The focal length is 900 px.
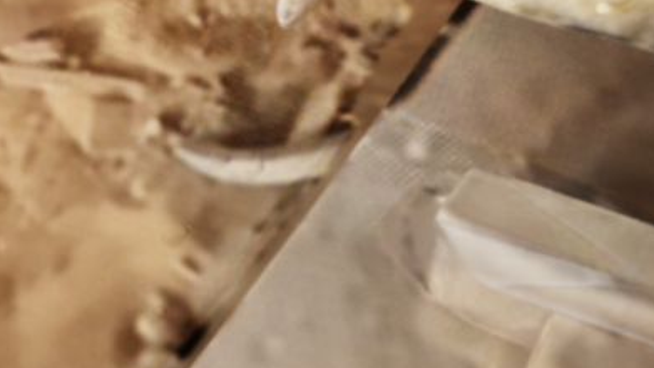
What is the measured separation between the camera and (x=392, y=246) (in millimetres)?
232

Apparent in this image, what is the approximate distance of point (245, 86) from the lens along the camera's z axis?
0.357m

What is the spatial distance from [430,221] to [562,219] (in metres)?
0.049

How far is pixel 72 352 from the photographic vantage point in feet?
0.944

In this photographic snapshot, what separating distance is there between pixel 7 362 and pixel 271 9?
0.181 meters

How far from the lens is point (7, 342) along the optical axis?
0.965 feet

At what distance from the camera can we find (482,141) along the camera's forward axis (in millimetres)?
249

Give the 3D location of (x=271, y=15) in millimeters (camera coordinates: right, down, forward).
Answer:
(-23, -71, 380)

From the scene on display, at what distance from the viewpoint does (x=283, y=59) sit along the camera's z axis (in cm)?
36.7

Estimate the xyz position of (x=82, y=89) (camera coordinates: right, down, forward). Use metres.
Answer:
(-0.099, -0.038, 0.360)

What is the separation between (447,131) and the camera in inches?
9.91

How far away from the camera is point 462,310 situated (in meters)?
0.214

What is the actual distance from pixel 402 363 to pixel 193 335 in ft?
0.307

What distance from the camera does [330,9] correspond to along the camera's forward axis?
38.1 centimetres

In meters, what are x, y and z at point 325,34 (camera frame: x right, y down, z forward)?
(-0.001, -0.062, 0.375)

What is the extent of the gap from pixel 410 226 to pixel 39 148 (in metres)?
0.178
